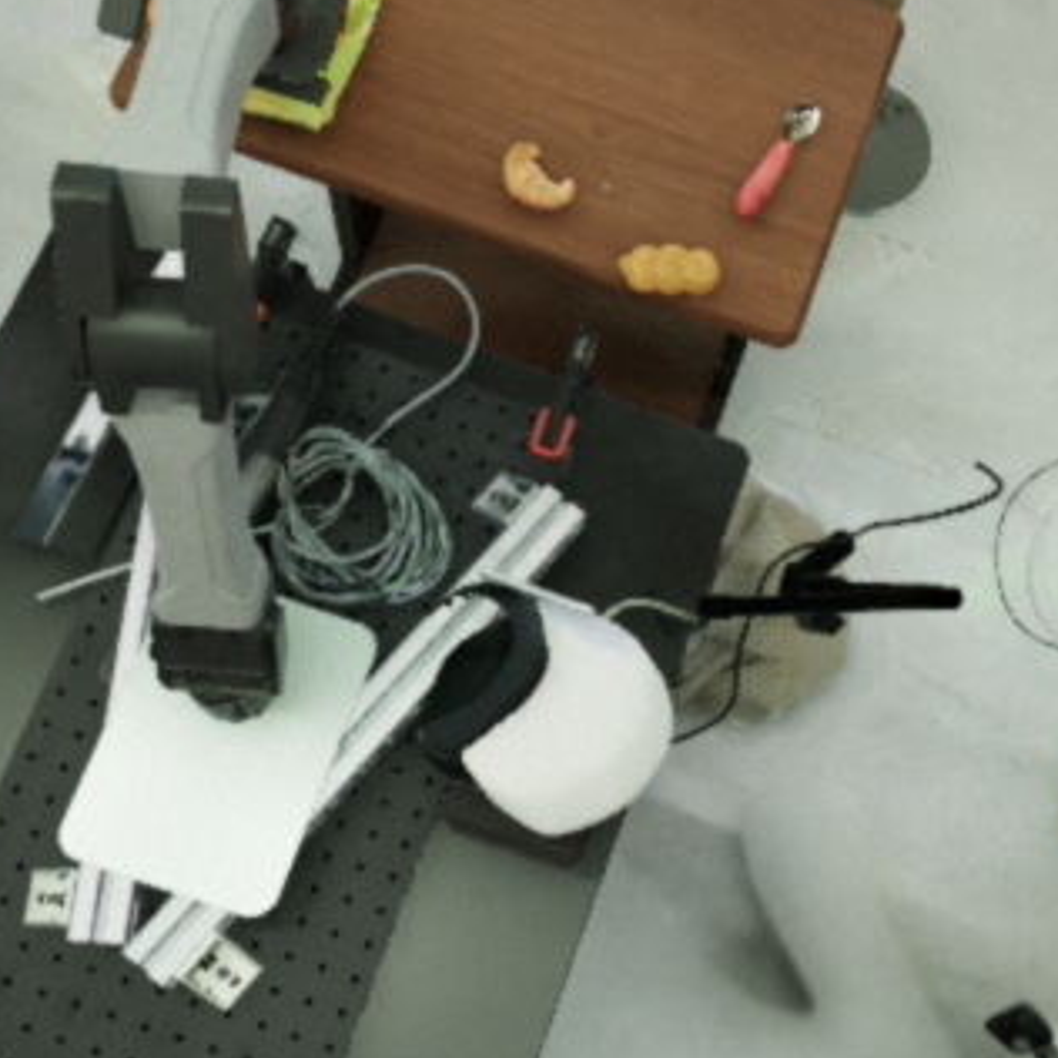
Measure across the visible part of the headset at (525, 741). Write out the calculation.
Real span ≈ 18.8 cm
Edge pixels: (488, 843), (576, 603)
Span in the image = √((576 − 488)² + (843 − 603)²) = 256 px
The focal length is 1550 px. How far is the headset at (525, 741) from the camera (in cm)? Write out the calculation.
Distance from the camera = focal length × real span ÷ span in the image = 1550 × 18.8 ÷ 256 = 113.8 cm
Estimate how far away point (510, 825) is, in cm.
112.0
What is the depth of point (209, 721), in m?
1.122
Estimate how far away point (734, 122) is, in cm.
133.6
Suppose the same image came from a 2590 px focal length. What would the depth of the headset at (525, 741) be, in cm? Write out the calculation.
Distance from the camera = focal length × real span ÷ span in the image = 2590 × 18.8 ÷ 256 = 190.2 cm
